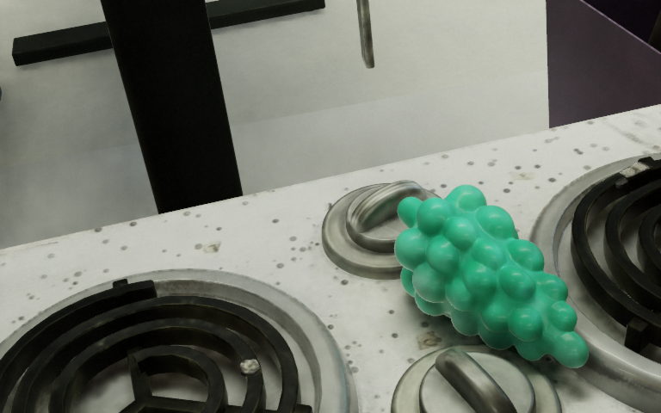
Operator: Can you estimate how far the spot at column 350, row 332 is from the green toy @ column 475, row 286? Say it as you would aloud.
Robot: Fifty-three millimetres
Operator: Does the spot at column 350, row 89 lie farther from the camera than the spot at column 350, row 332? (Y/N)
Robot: Y
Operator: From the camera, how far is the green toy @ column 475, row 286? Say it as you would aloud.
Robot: Two hundred ninety-six millimetres
